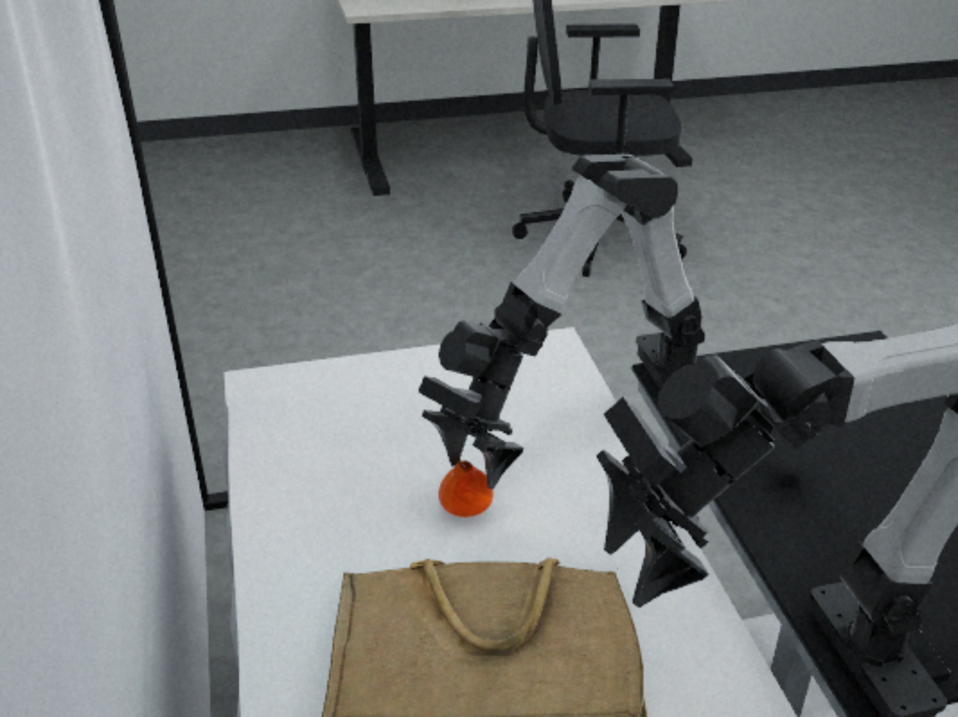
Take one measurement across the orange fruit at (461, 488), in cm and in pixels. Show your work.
True span ≈ 8.2 cm
Opposite edges: (444, 476), (488, 508)
Span in pixels = √((488 - 444)² + (508 - 476)²) = 54 px
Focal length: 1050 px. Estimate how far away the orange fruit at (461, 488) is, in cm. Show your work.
Depth = focal length · true span / span in pixels = 1050 · 8.2 / 54 = 159.4 cm
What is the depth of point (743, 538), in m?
1.46
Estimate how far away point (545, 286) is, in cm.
145.1
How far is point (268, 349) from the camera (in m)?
3.28
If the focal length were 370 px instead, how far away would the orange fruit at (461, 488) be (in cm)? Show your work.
Depth = focal length · true span / span in pixels = 370 · 8.2 / 54 = 56.2 cm
